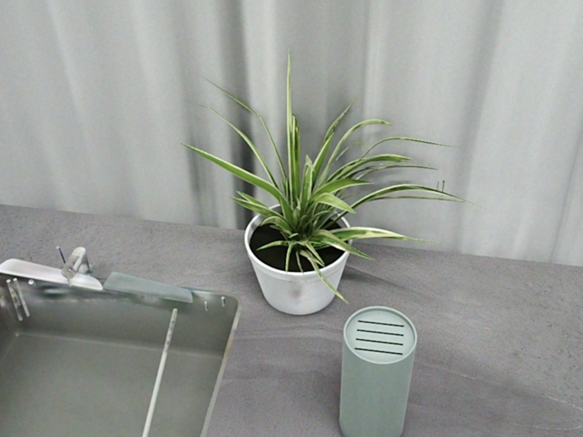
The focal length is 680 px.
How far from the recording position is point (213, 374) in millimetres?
1358

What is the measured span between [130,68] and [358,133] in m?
0.422

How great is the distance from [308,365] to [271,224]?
0.875ft

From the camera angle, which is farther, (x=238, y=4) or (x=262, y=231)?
(x=262, y=231)

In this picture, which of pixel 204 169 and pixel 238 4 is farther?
pixel 204 169

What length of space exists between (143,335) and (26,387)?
0.249 m

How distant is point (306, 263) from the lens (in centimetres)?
116.9

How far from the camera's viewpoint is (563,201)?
121.4cm

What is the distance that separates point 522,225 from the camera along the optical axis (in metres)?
1.278

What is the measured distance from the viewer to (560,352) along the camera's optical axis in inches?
45.73

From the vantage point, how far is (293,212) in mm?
1173

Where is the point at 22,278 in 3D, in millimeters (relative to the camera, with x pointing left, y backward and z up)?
(535, -1340, -118)

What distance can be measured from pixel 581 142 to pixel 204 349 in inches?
32.10

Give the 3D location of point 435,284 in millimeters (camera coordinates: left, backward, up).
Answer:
(-272, -1284, -125)

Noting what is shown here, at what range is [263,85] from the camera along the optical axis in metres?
1.182

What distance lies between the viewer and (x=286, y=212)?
1168mm

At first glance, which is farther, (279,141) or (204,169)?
(204,169)
